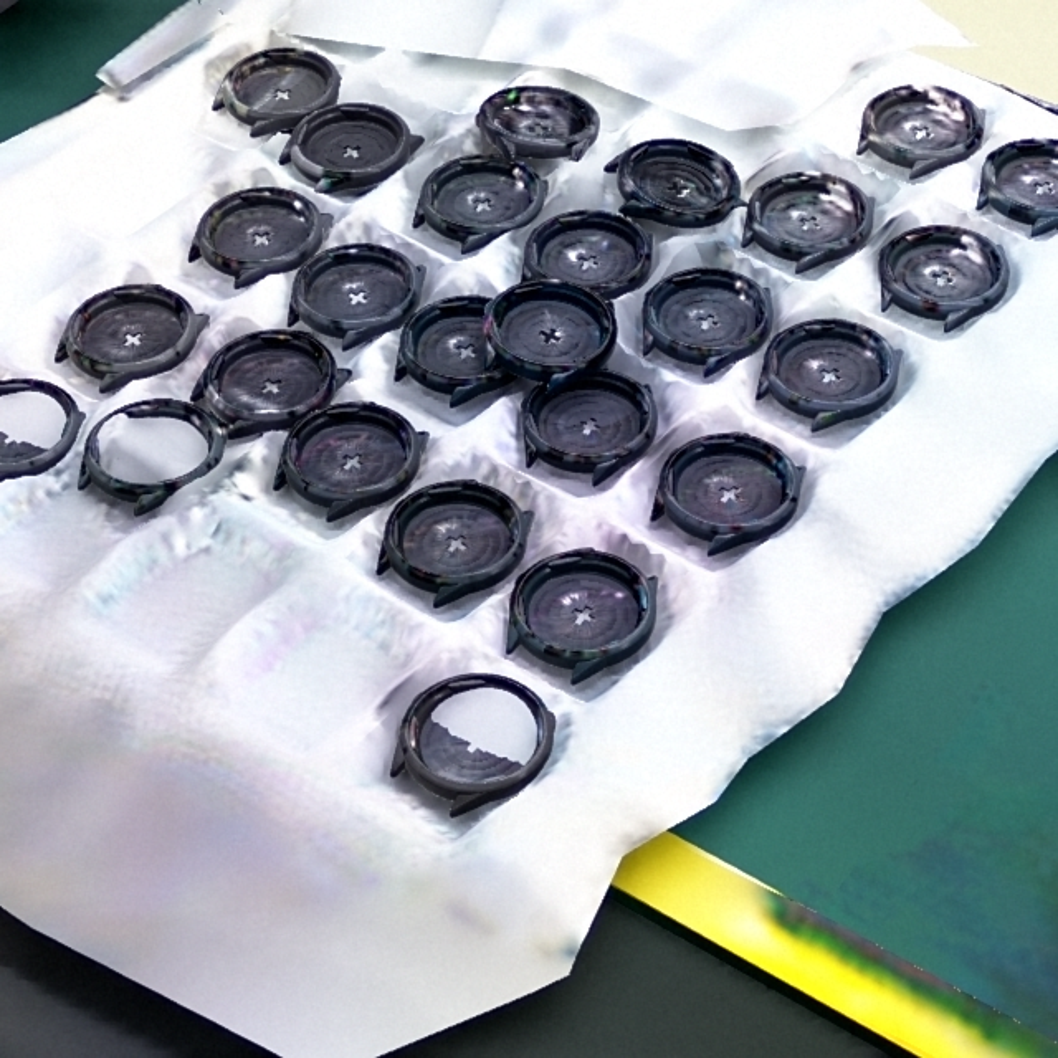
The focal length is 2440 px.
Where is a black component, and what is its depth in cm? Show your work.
Position in the image: (572, 119)
Endpoints: (476, 125), (599, 121)
Size in pixels = sqrt((599 - 476)^2 + (125 - 121)^2) = 123 px
Physical size ≈ 4.7 cm
Distance = focal length * physical size / size in pixels = 2440 * 4.7 / 123 = 93.2 cm
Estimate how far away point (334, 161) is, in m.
0.929
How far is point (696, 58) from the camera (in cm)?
95.3
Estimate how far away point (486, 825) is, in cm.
70.9
